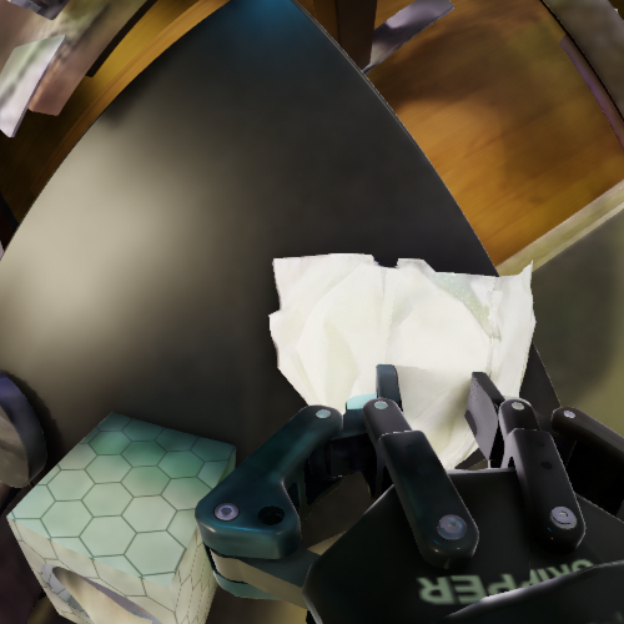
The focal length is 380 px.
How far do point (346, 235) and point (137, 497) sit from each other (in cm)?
19.4

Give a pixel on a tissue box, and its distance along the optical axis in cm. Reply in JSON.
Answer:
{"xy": [126, 499], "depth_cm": 18.2}

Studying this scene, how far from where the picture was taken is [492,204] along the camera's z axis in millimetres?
798

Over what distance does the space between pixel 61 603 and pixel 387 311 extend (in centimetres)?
27.7

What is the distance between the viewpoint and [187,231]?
225 mm

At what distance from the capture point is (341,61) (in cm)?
19.0

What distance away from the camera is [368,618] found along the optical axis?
48 millimetres

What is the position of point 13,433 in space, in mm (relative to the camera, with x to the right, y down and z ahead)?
(-270, 91, 253)

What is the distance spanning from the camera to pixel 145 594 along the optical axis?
0.138m

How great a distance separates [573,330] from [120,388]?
564mm

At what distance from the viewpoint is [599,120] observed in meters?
0.695

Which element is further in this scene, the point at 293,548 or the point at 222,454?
the point at 222,454

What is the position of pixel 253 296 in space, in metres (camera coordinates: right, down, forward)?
(-0.035, -0.010, 0.230)

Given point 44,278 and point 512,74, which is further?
point 512,74

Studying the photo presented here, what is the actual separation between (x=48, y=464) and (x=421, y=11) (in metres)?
0.997

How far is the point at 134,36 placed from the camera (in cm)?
78.5

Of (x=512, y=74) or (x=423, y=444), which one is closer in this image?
(x=423, y=444)

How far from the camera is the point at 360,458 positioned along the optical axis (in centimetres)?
11.3
